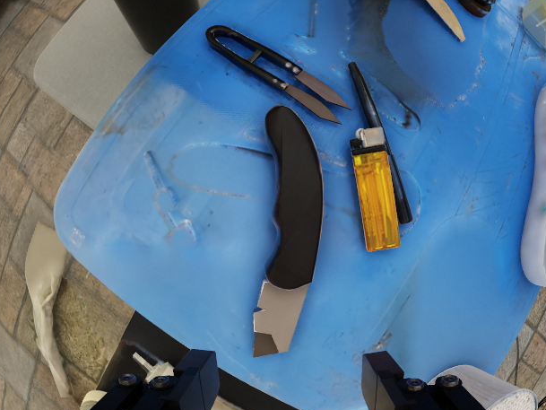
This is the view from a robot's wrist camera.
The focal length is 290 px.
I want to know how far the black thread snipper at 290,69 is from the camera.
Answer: 19 centimetres
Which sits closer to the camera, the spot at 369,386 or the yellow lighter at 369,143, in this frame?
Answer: the spot at 369,386
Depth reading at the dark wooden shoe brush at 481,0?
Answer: 20 centimetres
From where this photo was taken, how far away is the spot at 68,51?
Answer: 46 centimetres
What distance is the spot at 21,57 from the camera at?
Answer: 74 centimetres
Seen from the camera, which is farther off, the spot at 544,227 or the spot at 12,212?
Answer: the spot at 12,212
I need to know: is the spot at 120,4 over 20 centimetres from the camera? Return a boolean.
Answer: true
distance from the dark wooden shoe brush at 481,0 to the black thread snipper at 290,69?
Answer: 23 centimetres
